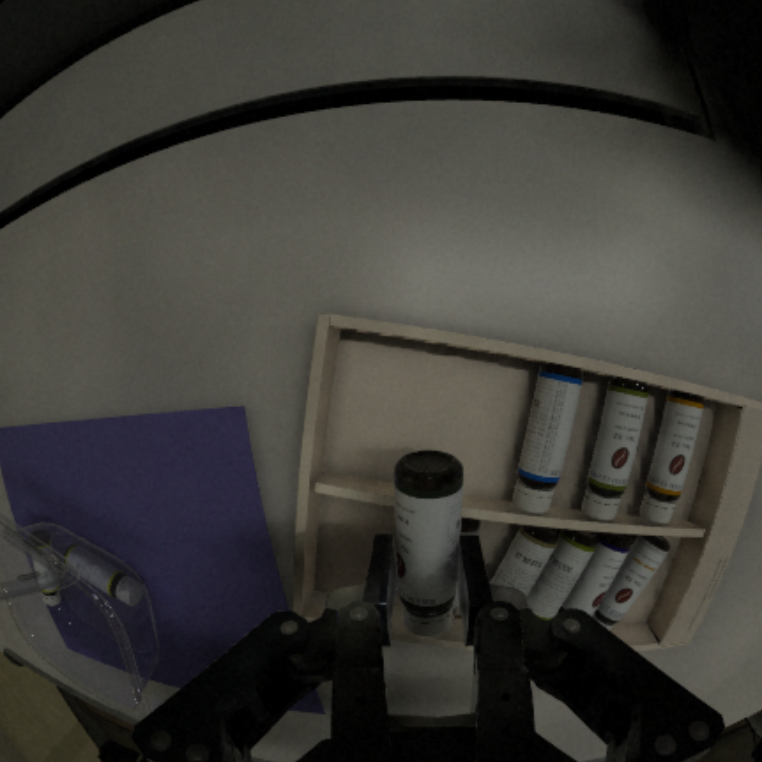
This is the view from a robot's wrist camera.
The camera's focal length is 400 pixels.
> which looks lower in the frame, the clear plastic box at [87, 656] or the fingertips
The clear plastic box at [87, 656].
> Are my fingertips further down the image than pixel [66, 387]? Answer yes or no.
Yes.
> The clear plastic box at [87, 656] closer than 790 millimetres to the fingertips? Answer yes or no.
Yes.
